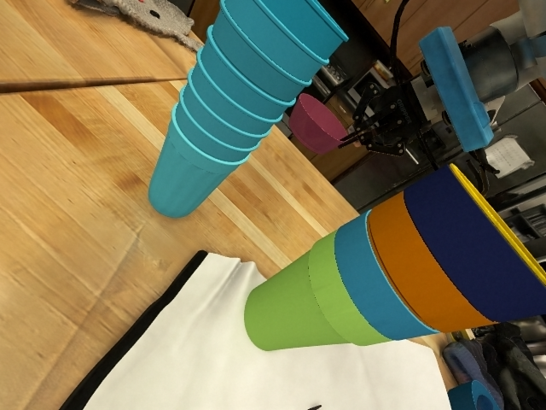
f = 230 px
<question>distance from the spot at 136,104 to the dark blue cup at 433,206? Report lengths in inches. Digits only.</question>
<answer>14.7</answer>
<question>please estimate depth for the spot at 237,394
Report lengths in inches. Digits only.</question>
<answer>8.0</answer>
<question>If I drew a straight line from the teal cup at 242,120 to the orange cup at 428,278, how long would it be? Report lengths in inches. Digits only.</question>
<answer>5.8</answer>
<question>Which is closer: the teal cup at 242,120, the spot at 419,339?</question>
<answer>teal cup at 242,120</answer>
<question>Say how much deeper the magenta bowl at 326,138 sits than the spot at 112,210. Report lengths in inches. Digits only.</question>
<answer>6.2</answer>
<question>Looking at this photo, is the dark blue cup at 433,206 farther from the camera than the spot at 268,202? Yes or no?</question>
<answer>no</answer>
<question>closer to camera: the orange cup at 428,278 or the spot at 136,104?</question>
<answer>orange cup at 428,278</answer>
